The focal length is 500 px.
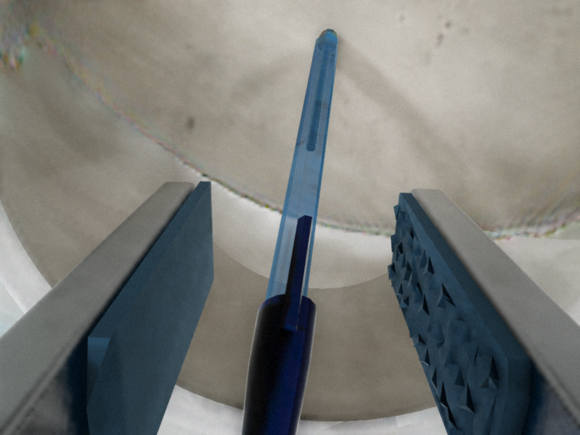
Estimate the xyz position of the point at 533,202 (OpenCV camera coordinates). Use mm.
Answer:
(71, -4, 148)

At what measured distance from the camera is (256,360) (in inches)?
3.65

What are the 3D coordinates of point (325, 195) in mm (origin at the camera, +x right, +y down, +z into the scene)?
(13, -8, 184)

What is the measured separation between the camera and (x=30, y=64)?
0.13 metres

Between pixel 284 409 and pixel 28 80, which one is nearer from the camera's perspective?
pixel 284 409

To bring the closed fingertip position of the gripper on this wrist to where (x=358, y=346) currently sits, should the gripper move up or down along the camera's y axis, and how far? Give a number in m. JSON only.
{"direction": "down", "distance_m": 0.033}

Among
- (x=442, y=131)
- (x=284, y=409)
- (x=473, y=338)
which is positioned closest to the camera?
(x=473, y=338)

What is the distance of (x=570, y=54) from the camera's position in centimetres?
14.3

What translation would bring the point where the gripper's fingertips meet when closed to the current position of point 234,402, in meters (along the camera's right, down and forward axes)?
(-0.013, 0.034, 0.005)

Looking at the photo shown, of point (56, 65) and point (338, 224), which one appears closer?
point (56, 65)

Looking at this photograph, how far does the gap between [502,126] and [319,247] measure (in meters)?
0.07

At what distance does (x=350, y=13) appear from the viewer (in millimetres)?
182

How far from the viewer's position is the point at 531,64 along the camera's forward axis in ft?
0.51

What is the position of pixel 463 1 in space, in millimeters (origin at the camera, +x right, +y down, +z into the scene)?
(57, -71, 166)

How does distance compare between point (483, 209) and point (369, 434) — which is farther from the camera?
point (483, 209)

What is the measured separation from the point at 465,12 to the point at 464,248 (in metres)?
0.13

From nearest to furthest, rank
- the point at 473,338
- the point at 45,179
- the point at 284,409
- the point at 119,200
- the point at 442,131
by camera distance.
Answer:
the point at 473,338
the point at 284,409
the point at 45,179
the point at 119,200
the point at 442,131

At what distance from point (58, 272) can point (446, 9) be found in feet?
0.47

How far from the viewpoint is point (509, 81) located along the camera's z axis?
162 mm

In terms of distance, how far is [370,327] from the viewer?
0.15 meters

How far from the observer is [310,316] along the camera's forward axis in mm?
99

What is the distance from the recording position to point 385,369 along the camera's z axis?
125 mm

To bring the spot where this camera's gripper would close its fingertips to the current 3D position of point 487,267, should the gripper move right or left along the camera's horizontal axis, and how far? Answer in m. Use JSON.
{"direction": "right", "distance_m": 0.022}

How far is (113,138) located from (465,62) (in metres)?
0.12

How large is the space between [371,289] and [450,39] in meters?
0.09

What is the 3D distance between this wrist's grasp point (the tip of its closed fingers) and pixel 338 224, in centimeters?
8.5

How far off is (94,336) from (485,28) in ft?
0.53
